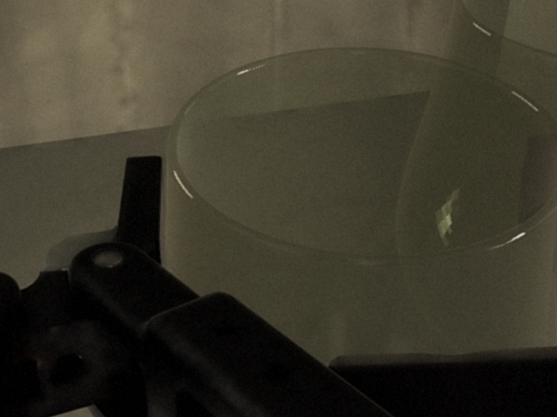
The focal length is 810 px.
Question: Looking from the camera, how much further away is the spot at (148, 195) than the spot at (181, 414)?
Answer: 0.042 m

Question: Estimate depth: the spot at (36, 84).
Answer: 0.335 m

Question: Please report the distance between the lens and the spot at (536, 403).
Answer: 0.095 m

